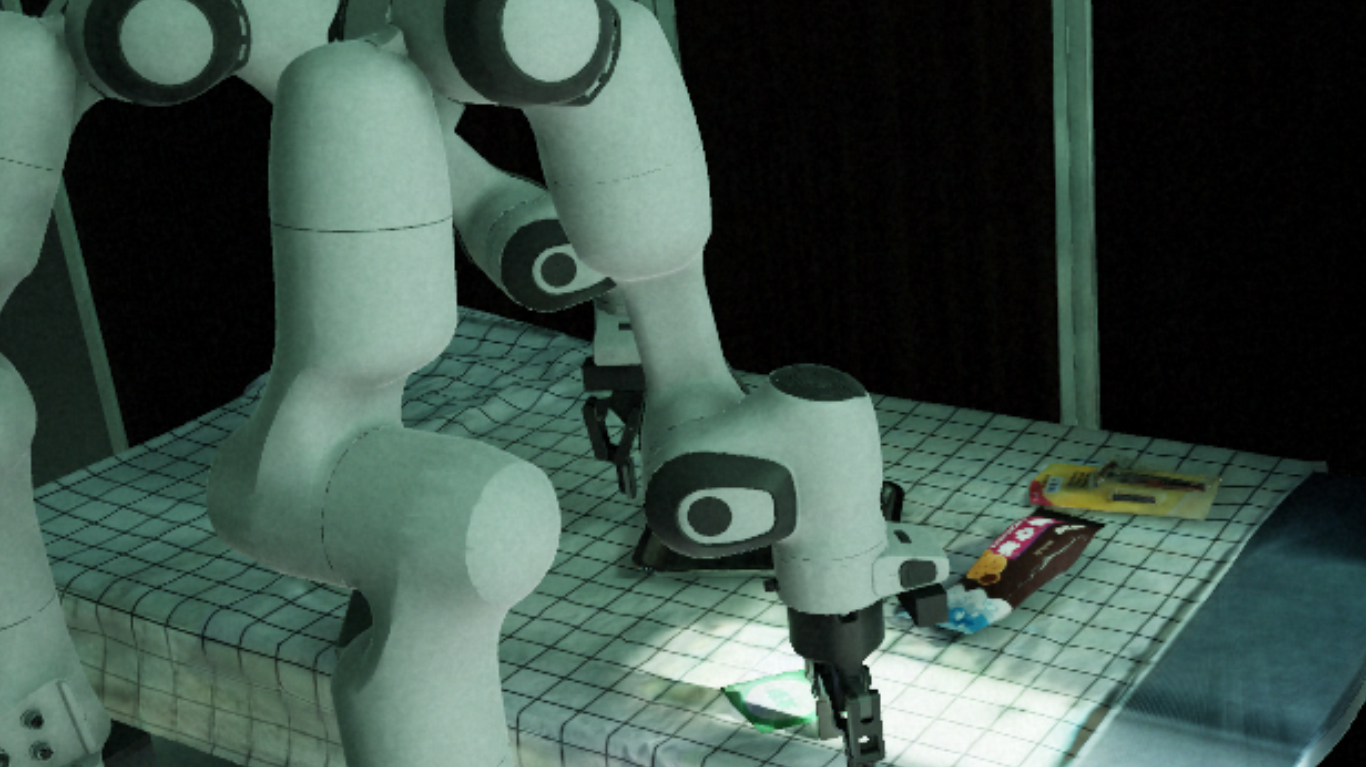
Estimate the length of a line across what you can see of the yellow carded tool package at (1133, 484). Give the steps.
Actual size ~ 18.8 cm
Edge pixels: (1037, 475), (1217, 493)
Size in the image = sqrt((1217 - 1037)**2 + (493 - 475)**2) = 181 px
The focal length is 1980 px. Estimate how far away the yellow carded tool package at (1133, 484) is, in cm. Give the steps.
Depth = focal length * actual size / size in the image = 1980 * 18.8 / 181 = 205.7 cm
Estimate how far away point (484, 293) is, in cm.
256.2
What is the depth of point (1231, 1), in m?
2.07
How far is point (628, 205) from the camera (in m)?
1.32
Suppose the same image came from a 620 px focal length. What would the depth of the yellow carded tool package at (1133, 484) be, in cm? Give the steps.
Depth = focal length * actual size / size in the image = 620 * 18.8 / 181 = 64.4 cm
